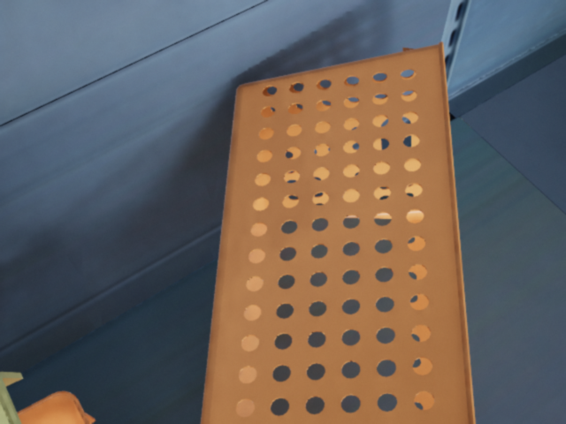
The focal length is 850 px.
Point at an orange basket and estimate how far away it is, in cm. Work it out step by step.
Pixel: (437, 251)
Opposite edges: (221, 232), (459, 232)
Size in the image = 459 - 221 = 238 px
True size ≈ 11.5 cm
Depth = focal length · true size / size in the image = 850 · 11.5 / 238 = 41.1 cm
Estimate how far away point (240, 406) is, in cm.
45.8
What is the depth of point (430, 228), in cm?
39.3
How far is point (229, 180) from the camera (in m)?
0.437
